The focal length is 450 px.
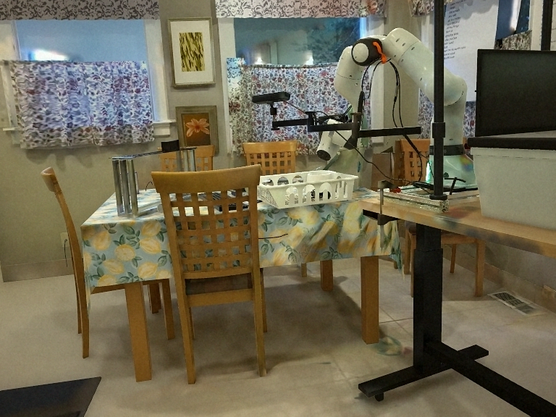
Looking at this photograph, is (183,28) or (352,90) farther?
(183,28)

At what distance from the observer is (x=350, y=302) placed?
277.8 cm

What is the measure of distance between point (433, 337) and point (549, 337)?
81.7 cm

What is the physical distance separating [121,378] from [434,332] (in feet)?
4.588

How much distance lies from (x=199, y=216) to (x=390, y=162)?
194.2cm

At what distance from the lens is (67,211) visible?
6.960 ft

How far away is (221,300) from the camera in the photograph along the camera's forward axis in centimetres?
199.9

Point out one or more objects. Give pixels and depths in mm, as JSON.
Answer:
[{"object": "chair", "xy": [234, 280], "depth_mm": 1995}, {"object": "white plastic container", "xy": [279, 200], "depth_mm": 1930}]

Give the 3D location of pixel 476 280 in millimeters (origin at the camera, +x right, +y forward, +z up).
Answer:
(1209, 2760, -438)

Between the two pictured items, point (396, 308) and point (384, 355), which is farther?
point (396, 308)

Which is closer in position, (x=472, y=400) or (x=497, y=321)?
(x=472, y=400)

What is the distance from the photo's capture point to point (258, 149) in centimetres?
355.3

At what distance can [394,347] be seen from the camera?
2.232 meters

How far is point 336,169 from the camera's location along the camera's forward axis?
7.612ft

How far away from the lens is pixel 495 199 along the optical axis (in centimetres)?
127.2

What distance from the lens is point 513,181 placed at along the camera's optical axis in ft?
3.964

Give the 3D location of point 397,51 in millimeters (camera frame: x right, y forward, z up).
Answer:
(430, 1640, 567)

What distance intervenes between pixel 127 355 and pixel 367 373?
46.51 inches
